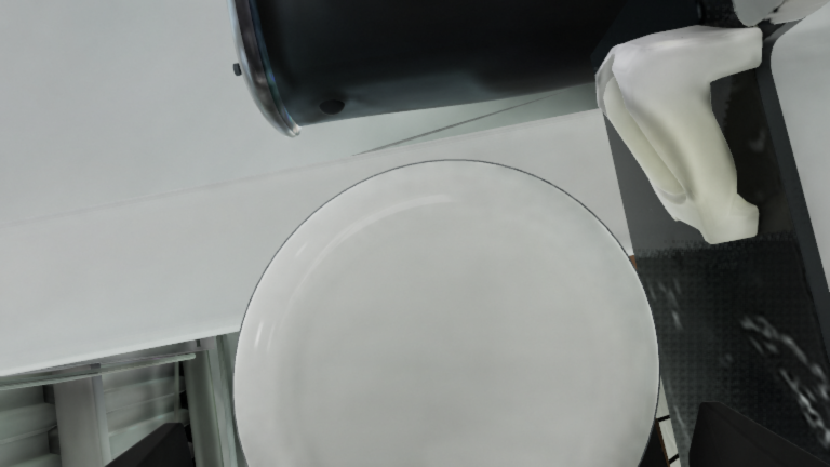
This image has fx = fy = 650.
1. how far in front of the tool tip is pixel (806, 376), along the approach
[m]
0.239 metres
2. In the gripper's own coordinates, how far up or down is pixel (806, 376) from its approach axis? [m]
Down: 0.187 metres
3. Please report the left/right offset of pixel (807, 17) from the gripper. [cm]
Right: 22.3 centimetres
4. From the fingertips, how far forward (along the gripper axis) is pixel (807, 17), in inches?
11.9 inches
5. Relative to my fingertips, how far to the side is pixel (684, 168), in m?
Right: 0.172 metres
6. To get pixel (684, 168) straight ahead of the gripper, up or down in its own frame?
Down
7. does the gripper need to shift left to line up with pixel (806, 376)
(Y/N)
N
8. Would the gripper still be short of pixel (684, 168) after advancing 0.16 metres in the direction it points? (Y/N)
Y
